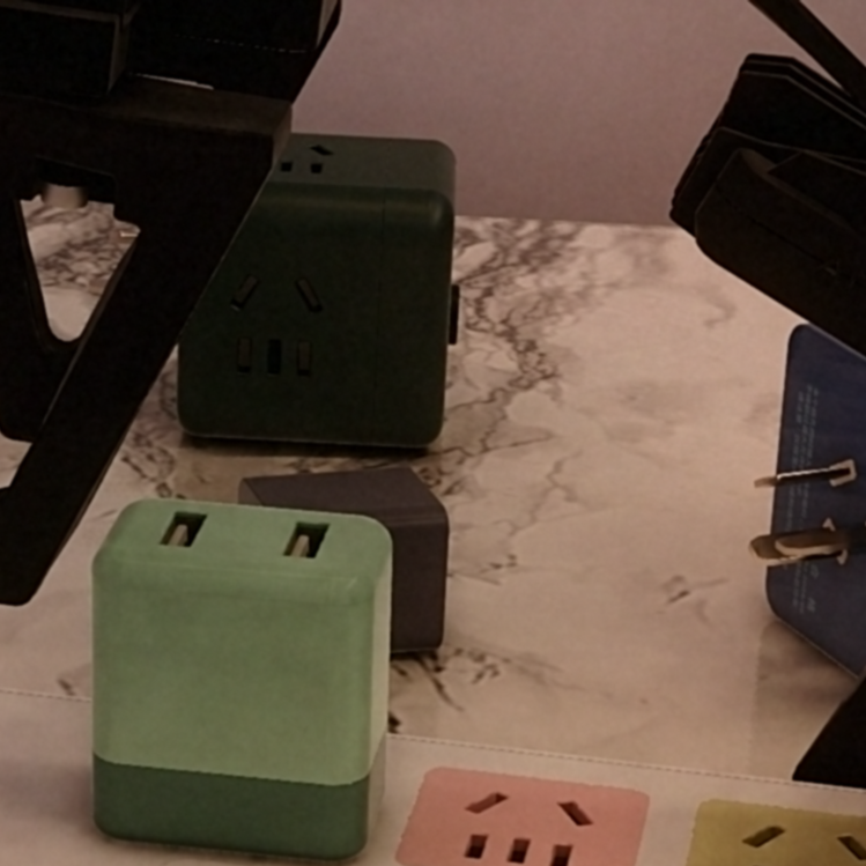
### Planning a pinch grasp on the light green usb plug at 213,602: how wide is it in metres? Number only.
0.043

